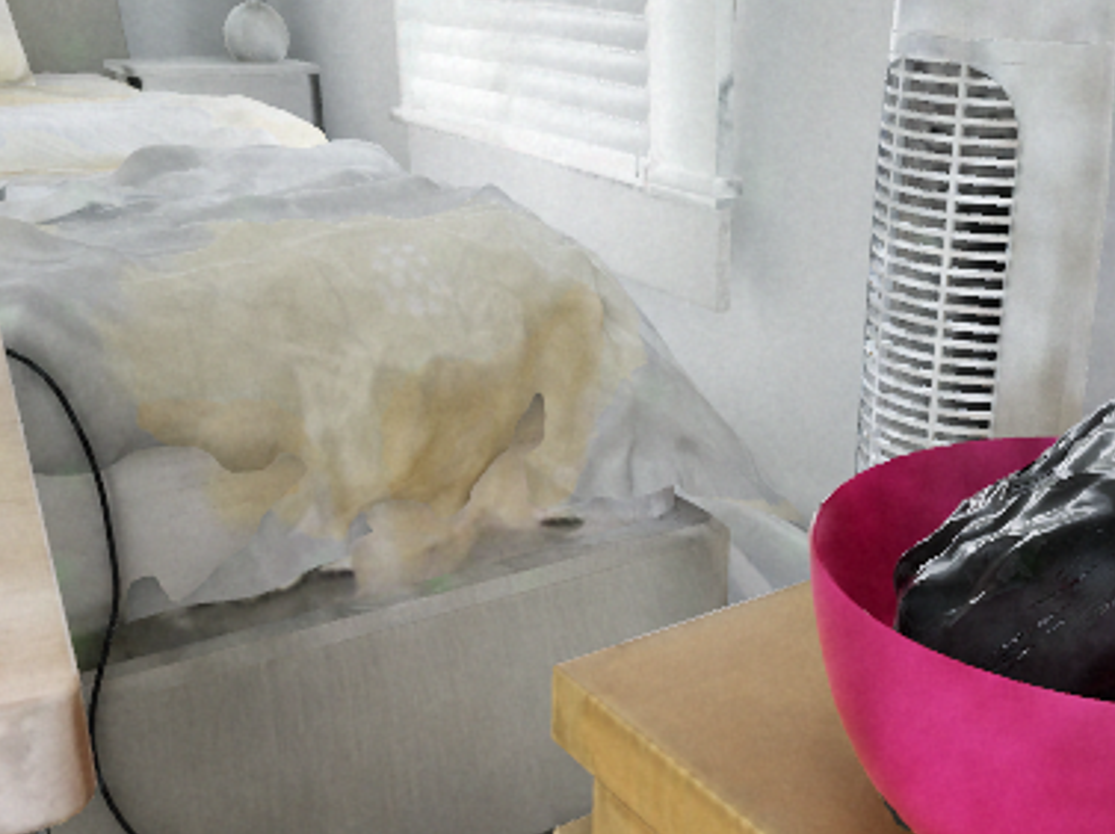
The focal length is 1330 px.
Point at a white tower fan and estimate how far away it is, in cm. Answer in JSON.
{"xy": [1012, 362], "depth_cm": 76.8}
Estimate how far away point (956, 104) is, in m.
0.738
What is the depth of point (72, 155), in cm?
167.9
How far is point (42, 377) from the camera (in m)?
0.892
